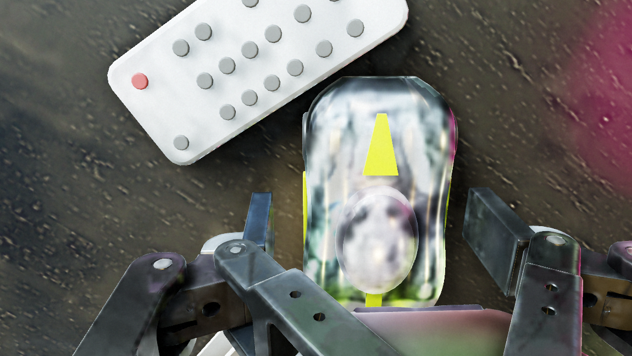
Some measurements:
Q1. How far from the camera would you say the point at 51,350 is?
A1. ~21.1 cm.

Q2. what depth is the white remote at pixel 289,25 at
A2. ~14.3 cm.

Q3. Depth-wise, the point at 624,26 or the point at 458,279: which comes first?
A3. The point at 624,26.

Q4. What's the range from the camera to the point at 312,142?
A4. ~14.9 cm.

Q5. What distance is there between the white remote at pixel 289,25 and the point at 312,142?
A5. ~3.9 cm.

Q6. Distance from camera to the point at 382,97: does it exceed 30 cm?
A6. No.

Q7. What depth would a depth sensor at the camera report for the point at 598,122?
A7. ~16.6 cm.

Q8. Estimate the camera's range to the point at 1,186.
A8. ~17.8 cm.

